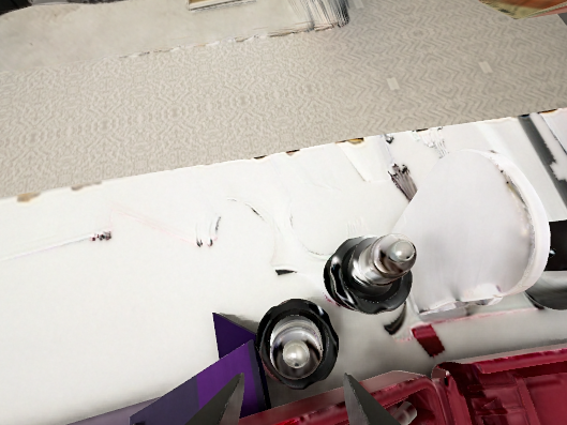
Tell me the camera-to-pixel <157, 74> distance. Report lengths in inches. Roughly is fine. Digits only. 37
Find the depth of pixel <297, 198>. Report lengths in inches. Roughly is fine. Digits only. 8
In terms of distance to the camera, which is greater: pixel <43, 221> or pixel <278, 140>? pixel <278, 140>
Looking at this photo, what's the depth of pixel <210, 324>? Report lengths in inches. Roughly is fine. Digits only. 7
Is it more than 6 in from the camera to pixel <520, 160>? yes
